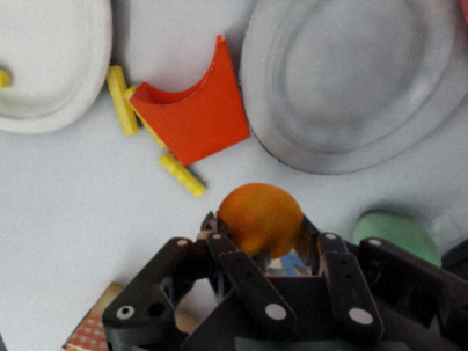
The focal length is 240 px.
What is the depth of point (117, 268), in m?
0.319
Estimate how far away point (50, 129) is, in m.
0.197
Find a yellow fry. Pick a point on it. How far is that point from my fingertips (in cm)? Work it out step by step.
Where the fingertips would meet: pixel (257, 221), depth ≈ 17.3 cm
Yellow fry: pixel (183, 174), depth ≈ 22.0 cm
Ahead = object depth − fingertip depth = 22.0 − 17.3 = 4.7 cm
Right of the fingertips ≈ -5.6 cm
Down from the fingertips ≈ -4.0 cm
Distance = √(ahead² + right² + down²) = √(4.7² + (-5.6)² + (-4.0)²) = 8.3 cm
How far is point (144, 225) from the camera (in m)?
0.273
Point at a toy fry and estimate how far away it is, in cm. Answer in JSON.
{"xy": [118, 80], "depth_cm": 18.1}
